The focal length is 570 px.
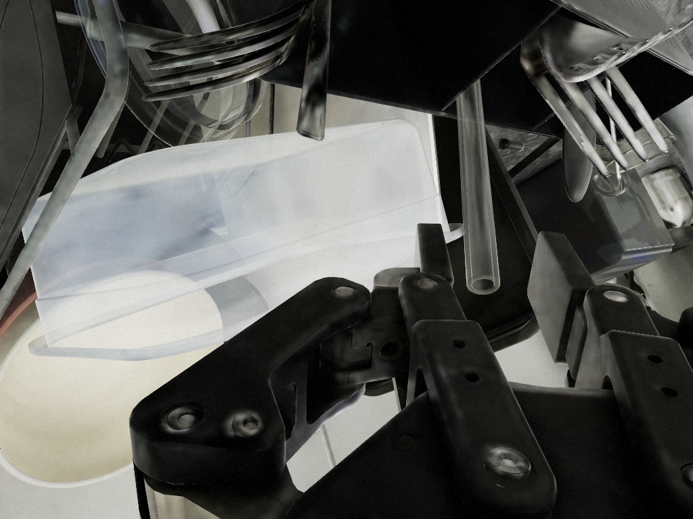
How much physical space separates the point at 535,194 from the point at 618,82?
0.741 m

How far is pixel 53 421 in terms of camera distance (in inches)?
15.26

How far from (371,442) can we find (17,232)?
0.188m

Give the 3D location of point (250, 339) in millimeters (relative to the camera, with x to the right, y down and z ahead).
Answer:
(-17, 14, 103)

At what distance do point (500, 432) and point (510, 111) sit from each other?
0.218 m

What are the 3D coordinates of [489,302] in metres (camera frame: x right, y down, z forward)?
(0.095, 0.029, 0.380)

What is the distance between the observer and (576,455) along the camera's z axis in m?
0.084

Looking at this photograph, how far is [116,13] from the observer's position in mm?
143

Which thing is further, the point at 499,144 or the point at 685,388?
the point at 499,144

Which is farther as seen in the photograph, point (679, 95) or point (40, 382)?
point (40, 382)

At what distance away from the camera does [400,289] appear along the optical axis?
125 mm

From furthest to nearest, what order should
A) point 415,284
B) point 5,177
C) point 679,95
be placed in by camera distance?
1. point 679,95
2. point 5,177
3. point 415,284

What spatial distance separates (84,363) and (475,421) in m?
0.388

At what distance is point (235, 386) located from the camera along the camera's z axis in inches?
3.59

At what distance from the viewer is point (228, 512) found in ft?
0.263

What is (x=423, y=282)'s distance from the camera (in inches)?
4.97

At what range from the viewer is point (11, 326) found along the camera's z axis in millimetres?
304
